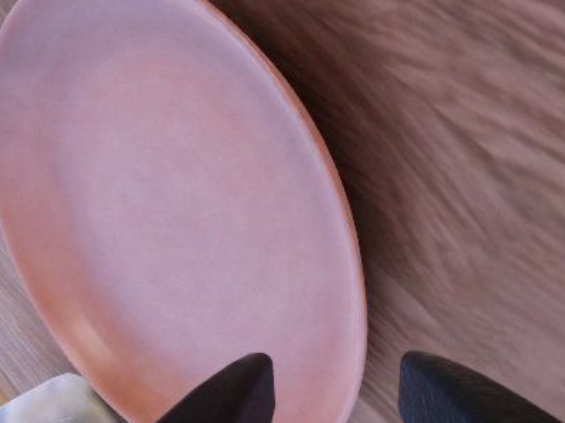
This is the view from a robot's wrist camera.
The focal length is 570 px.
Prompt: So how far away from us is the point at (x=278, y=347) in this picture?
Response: 20.0 cm.

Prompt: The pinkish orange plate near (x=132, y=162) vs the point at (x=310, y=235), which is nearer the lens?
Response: The point at (x=310, y=235).

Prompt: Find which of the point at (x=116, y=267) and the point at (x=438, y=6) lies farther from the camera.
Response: The point at (x=116, y=267).

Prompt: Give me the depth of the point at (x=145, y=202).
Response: 21.6 cm.

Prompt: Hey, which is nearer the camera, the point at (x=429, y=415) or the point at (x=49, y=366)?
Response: The point at (x=429, y=415).

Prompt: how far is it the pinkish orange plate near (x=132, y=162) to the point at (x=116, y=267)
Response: 5.7 cm.

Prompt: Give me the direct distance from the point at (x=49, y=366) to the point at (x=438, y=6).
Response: 34.0 cm.

